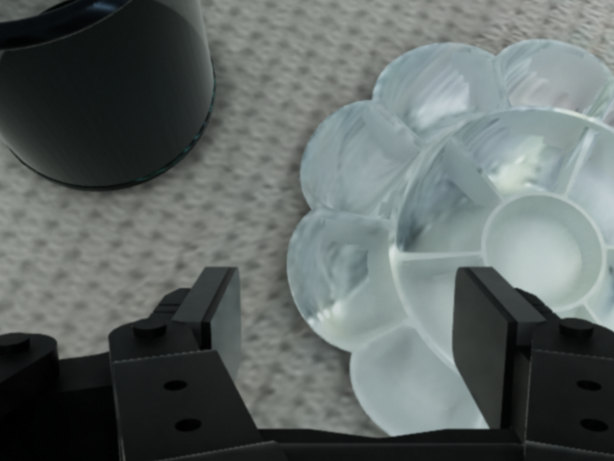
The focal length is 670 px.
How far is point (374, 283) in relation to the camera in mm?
226

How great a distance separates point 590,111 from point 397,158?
0.071 m

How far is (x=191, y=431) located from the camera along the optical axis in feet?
0.202

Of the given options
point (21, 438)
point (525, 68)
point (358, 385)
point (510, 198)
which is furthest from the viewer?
point (525, 68)

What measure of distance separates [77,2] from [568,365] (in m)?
0.127

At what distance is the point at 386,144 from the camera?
0.791ft

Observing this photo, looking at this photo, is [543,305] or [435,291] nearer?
[543,305]

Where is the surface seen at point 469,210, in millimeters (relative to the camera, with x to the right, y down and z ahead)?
(58, -7, 238)

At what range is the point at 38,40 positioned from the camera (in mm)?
149

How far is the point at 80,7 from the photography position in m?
0.149

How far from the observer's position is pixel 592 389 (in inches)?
2.82

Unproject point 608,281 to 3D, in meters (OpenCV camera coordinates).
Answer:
(0.105, 0.018, 0.232)

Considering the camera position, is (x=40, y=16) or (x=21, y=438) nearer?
(x=21, y=438)

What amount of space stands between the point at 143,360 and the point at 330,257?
6.11 inches

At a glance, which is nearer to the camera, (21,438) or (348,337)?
(21,438)

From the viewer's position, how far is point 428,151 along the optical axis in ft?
0.753

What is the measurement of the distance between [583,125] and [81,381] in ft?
0.659

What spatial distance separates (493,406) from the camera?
0.115 m

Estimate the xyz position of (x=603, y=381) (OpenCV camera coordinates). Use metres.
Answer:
(0.032, 0.016, 0.071)

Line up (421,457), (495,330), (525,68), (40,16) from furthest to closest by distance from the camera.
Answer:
(525,68) → (40,16) → (495,330) → (421,457)

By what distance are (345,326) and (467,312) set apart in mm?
92

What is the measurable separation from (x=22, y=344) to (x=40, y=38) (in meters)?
0.082

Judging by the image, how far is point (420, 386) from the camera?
0.219m
